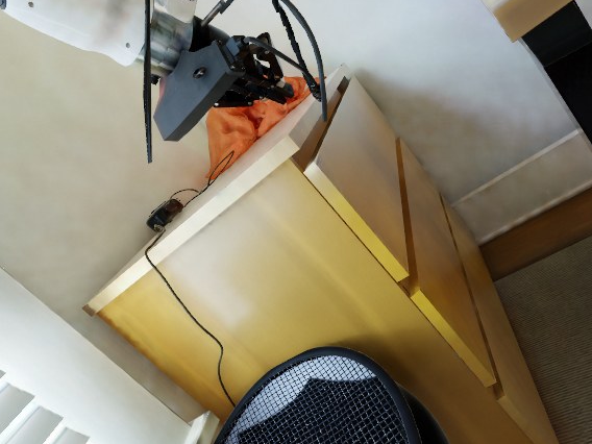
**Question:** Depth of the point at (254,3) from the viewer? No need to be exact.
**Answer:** I'd estimate 122 cm.

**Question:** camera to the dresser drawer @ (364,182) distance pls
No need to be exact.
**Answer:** It's about 63 cm away.

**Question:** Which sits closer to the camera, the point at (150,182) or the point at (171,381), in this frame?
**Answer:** The point at (171,381) sits closer.

